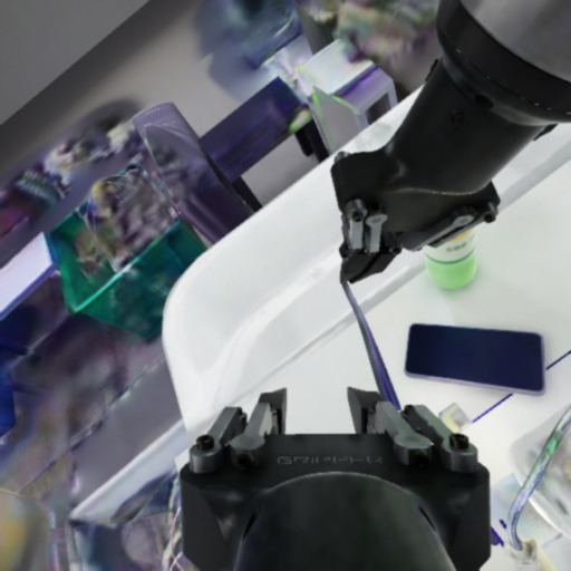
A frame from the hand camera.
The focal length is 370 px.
the point at 126,288 distance to camera: 154.8 cm
closer to viewer the long thin dark strip near 381,374 vs the dark smartphone near 522,352: The long thin dark strip
the point at 355,186 distance from lens: 17.7 cm
the point at 460,441 depth estimate: 10.8 cm
depth diff the point at 145,287 - the point at 85,558: 74.6 cm
